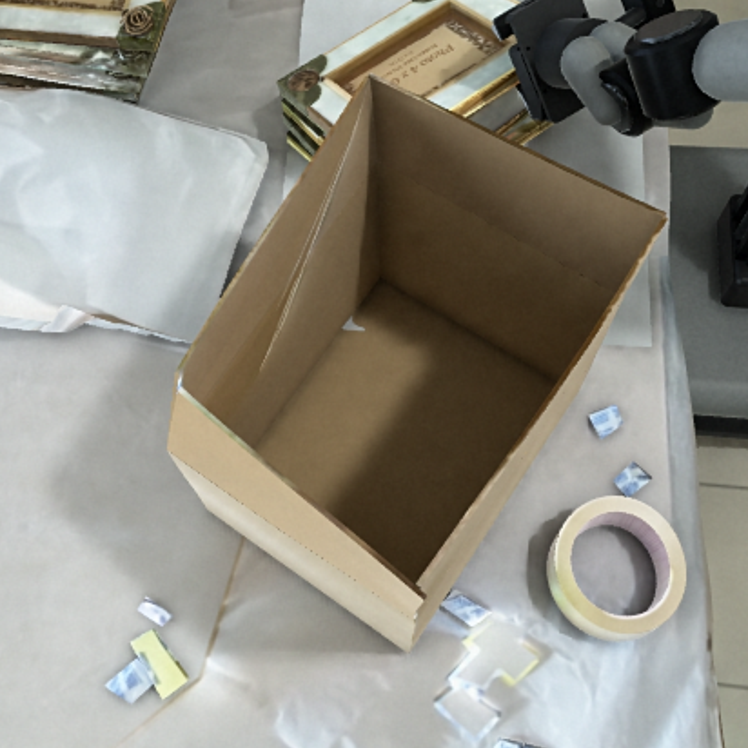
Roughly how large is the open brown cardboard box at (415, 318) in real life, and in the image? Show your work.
Actual span ≈ 35.8 cm
Opposite edges: (265, 551), (527, 147)
Apparent span = sqrt((527 - 265)^2 + (551 - 147)^2) = 482 px
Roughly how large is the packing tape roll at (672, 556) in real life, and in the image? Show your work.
Actual span ≈ 11.3 cm
Opposite edges: (561, 610), (671, 527)
Apparent span = sqrt((671 - 561)^2 + (610 - 527)^2) = 138 px
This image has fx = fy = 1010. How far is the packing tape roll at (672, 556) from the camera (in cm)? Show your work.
Depth = focal length * actual span / apparent span = 1010 * 11.3 / 138 = 82.7 cm
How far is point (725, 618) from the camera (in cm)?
157.5
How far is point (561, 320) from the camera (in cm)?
83.3
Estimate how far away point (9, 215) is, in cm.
100.9
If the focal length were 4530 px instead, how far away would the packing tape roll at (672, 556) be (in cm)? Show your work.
Depth = focal length * actual span / apparent span = 4530 * 11.3 / 138 = 370.9 cm
